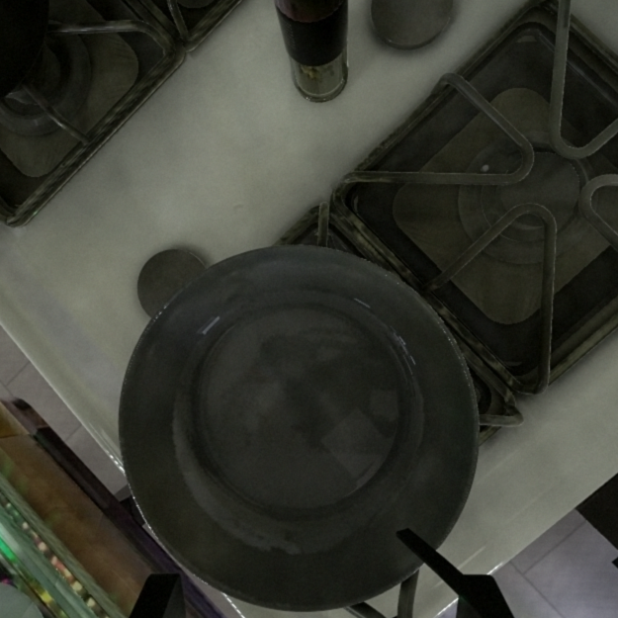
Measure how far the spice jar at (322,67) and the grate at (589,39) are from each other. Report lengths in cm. ~19.6 centimetres.
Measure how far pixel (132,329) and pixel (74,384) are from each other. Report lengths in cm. ~6.1 centimetres.
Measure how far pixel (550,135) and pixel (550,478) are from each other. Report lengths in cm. ~23.6 centimetres.
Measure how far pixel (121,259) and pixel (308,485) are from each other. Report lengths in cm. ~23.7 centimetres.
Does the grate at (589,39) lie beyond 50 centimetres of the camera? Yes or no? No.
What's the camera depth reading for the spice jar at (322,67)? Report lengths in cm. ~24.0 centimetres.
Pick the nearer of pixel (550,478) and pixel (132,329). Pixel (550,478).
